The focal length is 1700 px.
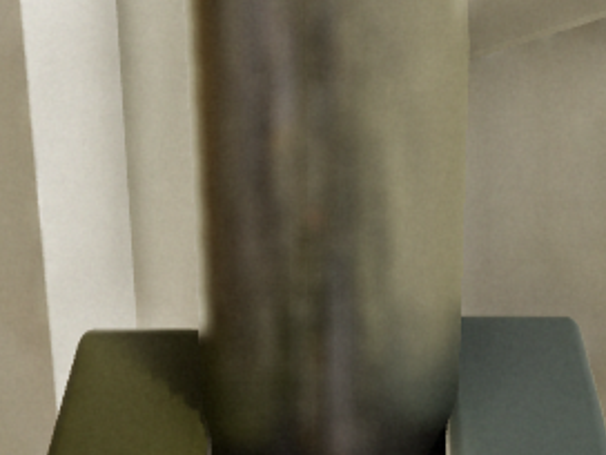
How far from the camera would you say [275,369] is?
7.3 centimetres

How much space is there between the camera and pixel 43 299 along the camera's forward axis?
16.4 centimetres

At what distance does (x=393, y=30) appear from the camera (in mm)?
66

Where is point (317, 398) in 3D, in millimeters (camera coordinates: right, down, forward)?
(1, 7, 73)

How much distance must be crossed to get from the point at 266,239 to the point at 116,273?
98 millimetres

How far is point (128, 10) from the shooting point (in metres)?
0.153

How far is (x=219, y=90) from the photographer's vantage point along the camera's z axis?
2.69 inches

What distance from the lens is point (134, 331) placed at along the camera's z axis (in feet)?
0.282

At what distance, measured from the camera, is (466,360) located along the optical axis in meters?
0.081

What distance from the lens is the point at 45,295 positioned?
16.3cm

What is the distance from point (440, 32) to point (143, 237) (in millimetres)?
99

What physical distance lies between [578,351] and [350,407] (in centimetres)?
1.4

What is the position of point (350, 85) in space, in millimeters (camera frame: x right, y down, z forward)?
(2, -6, 66)

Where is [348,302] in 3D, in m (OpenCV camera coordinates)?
(0.002, 0.003, 0.071)

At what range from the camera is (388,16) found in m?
0.065
